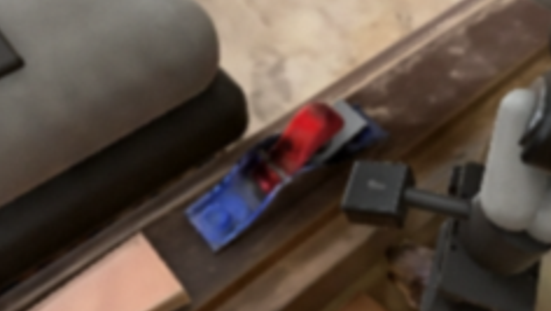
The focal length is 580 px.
Query: Tell me how far into the scene the point at <190, 43> sits, measured from the camera.
Result: 43.8 centimeters
Query: how far away is the point at <283, 125> from the camera in this shot
Result: 52.7 centimeters
Query: Range to the point at <267, 279>?
Result: 43.7 centimeters
